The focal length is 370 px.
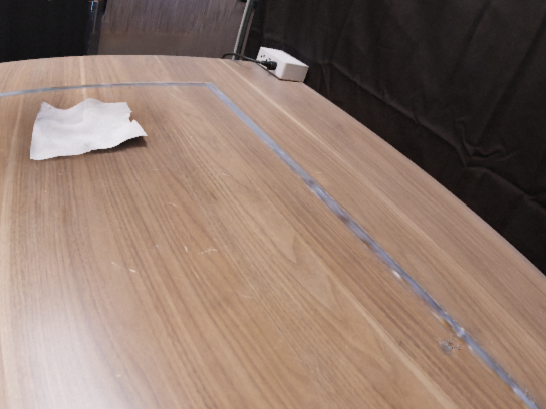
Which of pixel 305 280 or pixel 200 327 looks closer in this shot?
pixel 200 327

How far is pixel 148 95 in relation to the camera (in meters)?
0.583

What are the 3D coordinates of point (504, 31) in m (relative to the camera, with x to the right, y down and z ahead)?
(0.346, -0.289, 0.452)

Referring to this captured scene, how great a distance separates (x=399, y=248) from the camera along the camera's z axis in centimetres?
39.4

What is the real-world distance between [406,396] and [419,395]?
0.011 m

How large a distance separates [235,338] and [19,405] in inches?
6.34

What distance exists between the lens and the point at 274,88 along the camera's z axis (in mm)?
772

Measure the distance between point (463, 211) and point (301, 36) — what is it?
0.607 m

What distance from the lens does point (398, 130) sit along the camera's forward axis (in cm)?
65.0

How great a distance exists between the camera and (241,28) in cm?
101.4

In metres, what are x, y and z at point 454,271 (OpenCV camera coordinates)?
(0.209, 0.076, 0.382)

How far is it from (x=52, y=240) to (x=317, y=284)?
0.241 m

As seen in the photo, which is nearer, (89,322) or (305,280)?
(89,322)

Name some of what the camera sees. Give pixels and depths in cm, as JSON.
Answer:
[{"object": "white power socket box", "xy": [283, 61], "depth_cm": 82.0}, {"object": "white tissue", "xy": [49, 134], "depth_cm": 41.5}]

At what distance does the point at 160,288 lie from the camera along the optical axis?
0.273 metres

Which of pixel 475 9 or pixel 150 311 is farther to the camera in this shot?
pixel 475 9

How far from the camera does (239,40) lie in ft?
3.392

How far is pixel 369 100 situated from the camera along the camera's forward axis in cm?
70.7
